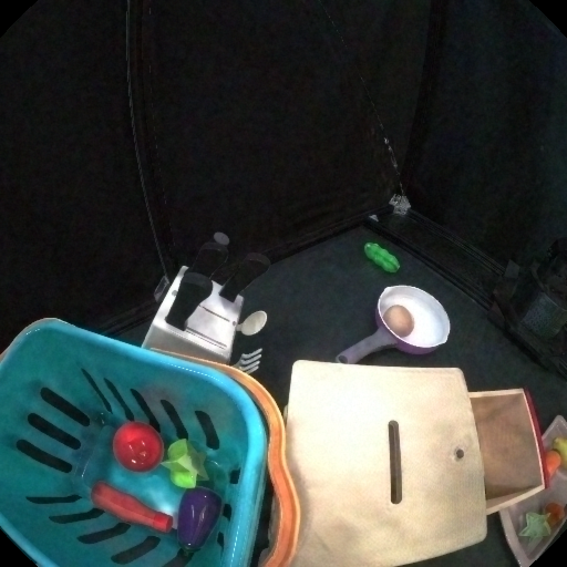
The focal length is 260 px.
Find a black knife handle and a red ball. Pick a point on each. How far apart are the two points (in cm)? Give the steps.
Black knife handle: pixel (210, 253), depth ≈ 17.2 cm
Red ball: pixel (133, 439), depth ≈ 17.6 cm
Difference in the image plane ≈ 18.3 cm
Depth difference = 17.6 - 17.2 = 0.4 cm
Straight-line distance = sqrt(difference in the image plane^2 + depth difference^2) = sqrt(18.3^2 + 0.4^2) = 18.3 cm
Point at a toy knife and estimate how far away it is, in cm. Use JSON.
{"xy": [248, 270], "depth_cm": 20.0}
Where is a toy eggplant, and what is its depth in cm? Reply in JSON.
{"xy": [207, 511], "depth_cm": 14.8}
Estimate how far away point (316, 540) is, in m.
0.092
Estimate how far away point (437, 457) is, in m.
0.125
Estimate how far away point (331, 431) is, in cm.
14.5
